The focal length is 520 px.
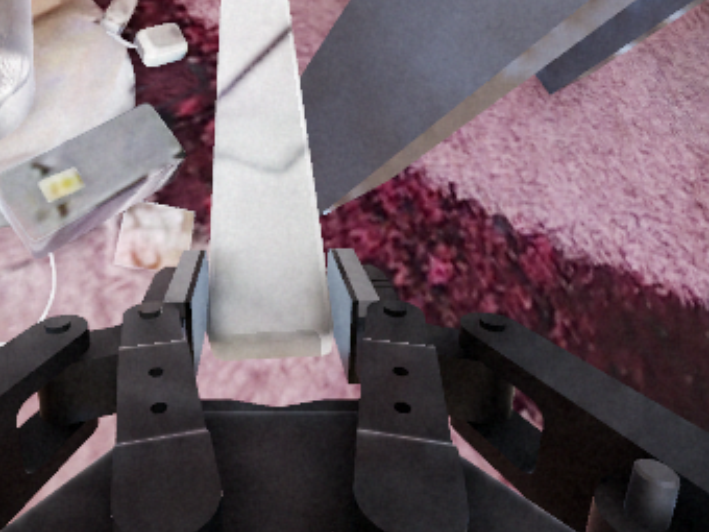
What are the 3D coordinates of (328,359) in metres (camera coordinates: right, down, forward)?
(-0.040, 0.113, 0.669)

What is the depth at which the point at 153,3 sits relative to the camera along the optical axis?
668 mm

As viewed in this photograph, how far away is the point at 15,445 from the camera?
84 millimetres

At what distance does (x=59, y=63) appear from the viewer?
573 millimetres

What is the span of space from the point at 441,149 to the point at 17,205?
0.613m

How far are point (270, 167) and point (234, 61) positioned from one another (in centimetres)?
7.3

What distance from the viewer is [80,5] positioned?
1.984 feet

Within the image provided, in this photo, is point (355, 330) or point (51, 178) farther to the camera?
point (51, 178)

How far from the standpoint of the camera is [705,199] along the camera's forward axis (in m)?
1.092

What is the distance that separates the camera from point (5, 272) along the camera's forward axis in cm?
51.0

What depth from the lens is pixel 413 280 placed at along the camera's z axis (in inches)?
29.79

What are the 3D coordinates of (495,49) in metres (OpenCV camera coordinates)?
(0.098, -0.160, 0.393)

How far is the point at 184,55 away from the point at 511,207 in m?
0.551

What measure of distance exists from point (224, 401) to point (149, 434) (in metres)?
0.020

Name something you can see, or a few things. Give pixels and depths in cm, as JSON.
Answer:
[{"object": "grey case", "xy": [103, 159], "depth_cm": 51.2}, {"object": "small square tile", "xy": [157, 243], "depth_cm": 58.9}, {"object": "white remote control", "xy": [251, 147], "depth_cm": 18.9}, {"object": "white small plug adapter", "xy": [157, 40], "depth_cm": 63.1}]

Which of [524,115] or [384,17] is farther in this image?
[524,115]

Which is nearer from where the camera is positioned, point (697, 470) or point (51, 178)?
point (697, 470)

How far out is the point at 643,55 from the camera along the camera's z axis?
1142 millimetres
